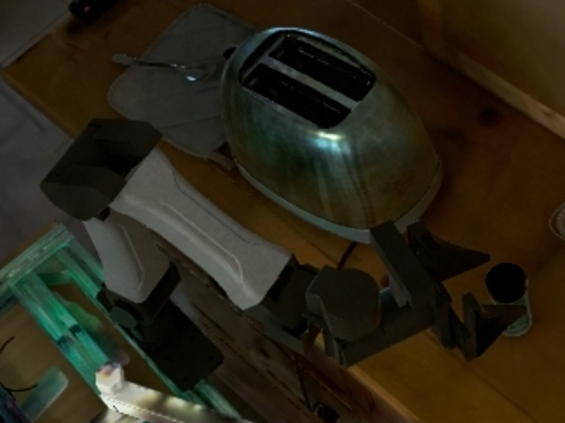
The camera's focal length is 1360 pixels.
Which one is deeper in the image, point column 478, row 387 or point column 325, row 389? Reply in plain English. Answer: Comparing how far point column 325, row 389 and point column 478, row 387 are from the camera, the farther is point column 325, row 389.
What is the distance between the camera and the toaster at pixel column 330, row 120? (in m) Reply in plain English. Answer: The picture puts the toaster at pixel column 330, row 120 at a depth of 1.61 meters.
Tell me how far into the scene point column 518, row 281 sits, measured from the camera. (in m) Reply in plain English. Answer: From the lens, point column 518, row 281 is about 1.46 meters away.
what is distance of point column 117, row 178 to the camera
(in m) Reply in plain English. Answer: In camera coordinates, point column 117, row 178 has a depth of 1.34 meters.
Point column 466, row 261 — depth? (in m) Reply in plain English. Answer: The camera sees point column 466, row 261 at a depth of 1.47 meters.
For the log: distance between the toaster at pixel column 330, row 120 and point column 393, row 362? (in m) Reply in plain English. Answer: The actual distance between the toaster at pixel column 330, row 120 and point column 393, row 362 is close to 0.30 meters.
